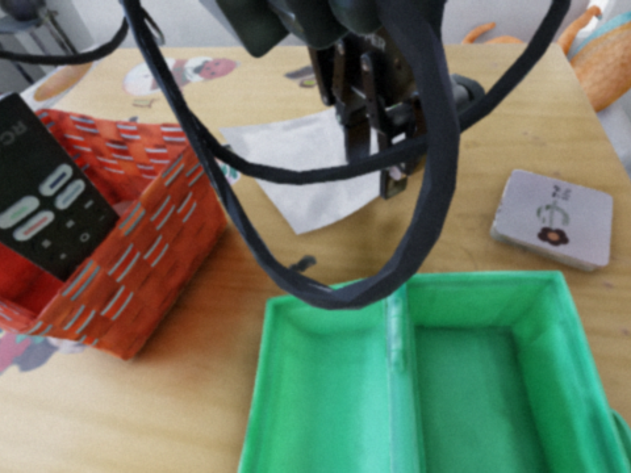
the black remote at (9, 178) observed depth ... 118 mm
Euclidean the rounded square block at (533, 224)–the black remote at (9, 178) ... 276 mm
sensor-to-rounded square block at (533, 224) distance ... 218 mm
